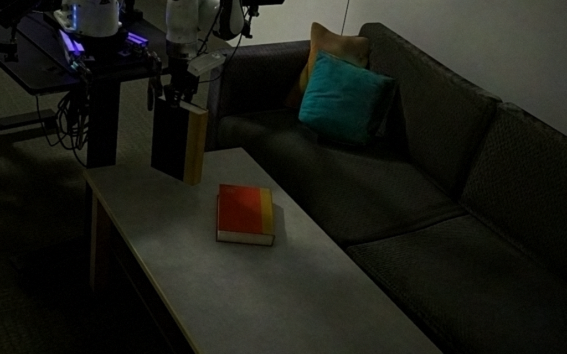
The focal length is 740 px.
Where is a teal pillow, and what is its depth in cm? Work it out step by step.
Pixel: (354, 113)
Opposite edges: (306, 87), (383, 117)
Size in the image = sqrt((383 - 306)**2 + (117 - 87)**2) = 83 px
True size ~ 30.6 cm
Distance = focal length * true size / size in the image = 740 * 30.6 / 83 = 272.8 cm
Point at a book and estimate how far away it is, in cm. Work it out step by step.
Pixel: (178, 141)
Opposite edges: (173, 177), (182, 99)
Size in the image = sqrt((182 - 173)**2 + (177 - 99)**2) = 79 px
True size ~ 24.6 cm
Distance = focal length * true size / size in the image = 740 * 24.6 / 79 = 230.4 cm
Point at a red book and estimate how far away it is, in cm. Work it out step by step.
Pixel: (253, 211)
Opposite edges: (216, 212), (273, 218)
Size in the image = sqrt((273 - 216)**2 + (218 - 212)**2) = 57 px
True size ~ 17.4 cm
Distance = focal length * true size / size in the image = 740 * 17.4 / 57 = 225.9 cm
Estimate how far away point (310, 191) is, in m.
2.46
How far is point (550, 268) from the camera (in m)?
2.26
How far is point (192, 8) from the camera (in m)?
2.00
